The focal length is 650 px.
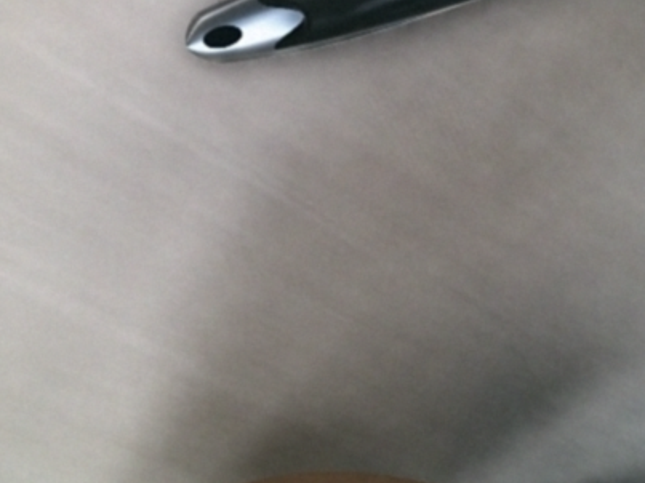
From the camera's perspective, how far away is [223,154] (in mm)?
201

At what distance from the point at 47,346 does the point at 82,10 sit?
0.126 metres

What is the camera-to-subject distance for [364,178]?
20.5 centimetres

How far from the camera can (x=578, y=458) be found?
275 mm

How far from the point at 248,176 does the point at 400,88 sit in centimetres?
5.5

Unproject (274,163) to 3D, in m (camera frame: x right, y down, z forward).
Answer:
(-0.015, -0.024, 0.203)

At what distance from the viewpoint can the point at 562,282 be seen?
22.5cm

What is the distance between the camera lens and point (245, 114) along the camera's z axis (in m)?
0.194

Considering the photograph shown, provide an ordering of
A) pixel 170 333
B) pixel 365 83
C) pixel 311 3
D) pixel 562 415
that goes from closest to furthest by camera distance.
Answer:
pixel 311 3, pixel 365 83, pixel 170 333, pixel 562 415

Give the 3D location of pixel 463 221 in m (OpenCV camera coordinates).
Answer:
(0.046, -0.007, 0.213)

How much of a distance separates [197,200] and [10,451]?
0.488ft

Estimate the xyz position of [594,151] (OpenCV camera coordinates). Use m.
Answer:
(0.085, -0.028, 0.198)

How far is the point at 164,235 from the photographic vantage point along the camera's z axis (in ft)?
0.714

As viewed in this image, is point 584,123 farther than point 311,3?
Yes

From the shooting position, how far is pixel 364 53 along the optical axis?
0.183 m

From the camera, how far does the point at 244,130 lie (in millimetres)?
197

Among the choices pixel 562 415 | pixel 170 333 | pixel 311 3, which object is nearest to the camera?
pixel 311 3

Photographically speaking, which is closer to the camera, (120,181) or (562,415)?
(120,181)

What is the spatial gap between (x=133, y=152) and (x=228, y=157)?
29 millimetres

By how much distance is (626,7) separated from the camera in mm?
175

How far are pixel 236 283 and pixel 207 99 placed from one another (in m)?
0.067

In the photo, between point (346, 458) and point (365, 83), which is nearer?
point (365, 83)

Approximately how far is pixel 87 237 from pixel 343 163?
0.089 metres
